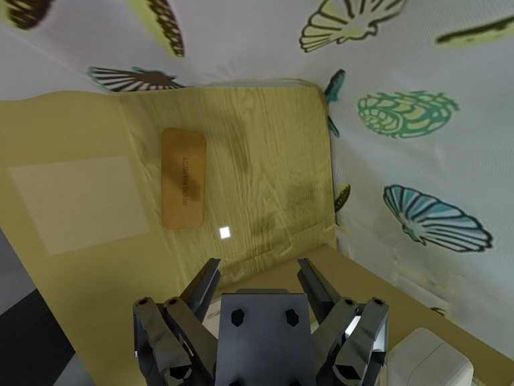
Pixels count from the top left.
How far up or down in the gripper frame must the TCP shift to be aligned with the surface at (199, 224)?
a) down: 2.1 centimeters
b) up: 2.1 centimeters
b) up: 2.1 centimeters
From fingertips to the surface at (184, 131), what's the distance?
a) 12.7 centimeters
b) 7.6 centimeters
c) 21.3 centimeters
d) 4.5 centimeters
c) 21.3 centimeters
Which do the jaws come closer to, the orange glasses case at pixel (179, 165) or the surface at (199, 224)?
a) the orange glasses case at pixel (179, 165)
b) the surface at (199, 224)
b) the surface at (199, 224)
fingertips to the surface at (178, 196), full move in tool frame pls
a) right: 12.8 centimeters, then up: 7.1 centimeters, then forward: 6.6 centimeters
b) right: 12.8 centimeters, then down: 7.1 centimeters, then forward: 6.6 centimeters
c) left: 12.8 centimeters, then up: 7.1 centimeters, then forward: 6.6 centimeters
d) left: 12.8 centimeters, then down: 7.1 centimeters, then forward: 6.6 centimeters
c) left: 12.8 centimeters, then up: 7.1 centimeters, then forward: 6.6 centimeters
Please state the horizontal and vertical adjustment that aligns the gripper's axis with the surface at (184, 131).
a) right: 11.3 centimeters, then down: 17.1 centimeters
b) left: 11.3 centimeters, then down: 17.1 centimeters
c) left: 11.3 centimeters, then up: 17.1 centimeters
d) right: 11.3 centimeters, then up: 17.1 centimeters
c) left: 11.3 centimeters, then up: 17.1 centimeters
